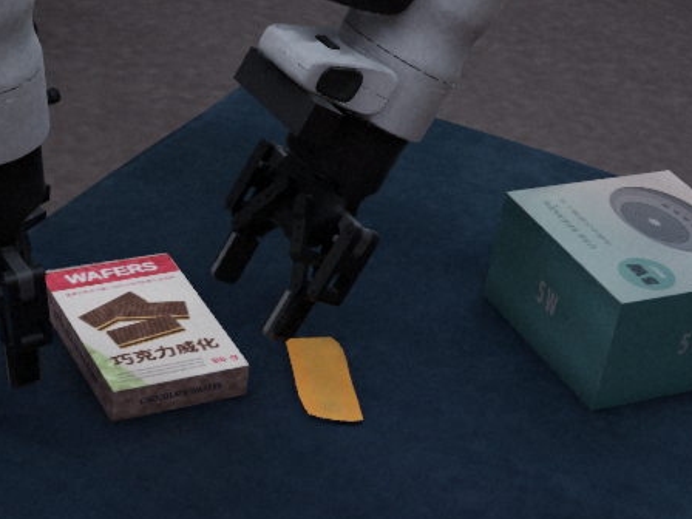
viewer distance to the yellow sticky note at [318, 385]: 108.2 centimetres.
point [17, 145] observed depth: 87.1 centimetres.
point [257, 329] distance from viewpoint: 113.7 centimetres.
